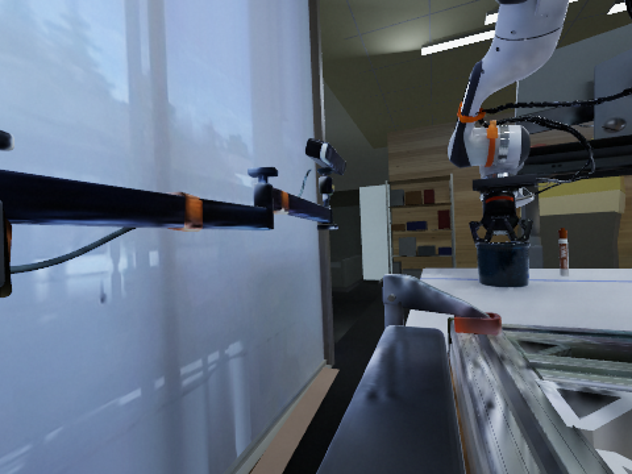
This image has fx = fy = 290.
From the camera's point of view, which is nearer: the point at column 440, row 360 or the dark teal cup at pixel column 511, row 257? the point at column 440, row 360
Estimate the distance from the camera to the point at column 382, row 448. approx. 9 cm
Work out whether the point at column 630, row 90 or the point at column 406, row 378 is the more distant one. the point at column 630, row 90
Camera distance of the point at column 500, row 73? approx. 57 cm
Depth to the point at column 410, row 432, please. approx. 10 cm
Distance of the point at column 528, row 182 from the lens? approx. 65 cm
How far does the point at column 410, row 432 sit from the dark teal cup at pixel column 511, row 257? approx. 61 cm
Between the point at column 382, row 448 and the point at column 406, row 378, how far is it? approx. 5 cm
